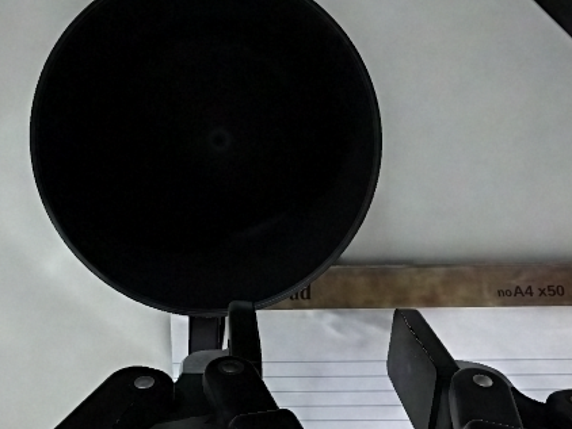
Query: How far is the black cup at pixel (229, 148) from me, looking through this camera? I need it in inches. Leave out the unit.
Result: 11.2
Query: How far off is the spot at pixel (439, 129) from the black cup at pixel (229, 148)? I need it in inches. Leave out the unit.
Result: 4.2
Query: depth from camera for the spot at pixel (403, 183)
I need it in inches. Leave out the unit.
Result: 11.6
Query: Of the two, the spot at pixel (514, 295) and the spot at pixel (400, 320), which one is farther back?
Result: spot at pixel (514, 295)
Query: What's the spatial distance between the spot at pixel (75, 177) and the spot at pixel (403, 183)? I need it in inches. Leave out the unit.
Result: 6.4
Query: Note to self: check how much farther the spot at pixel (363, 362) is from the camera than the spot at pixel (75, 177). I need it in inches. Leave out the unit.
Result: 2.9
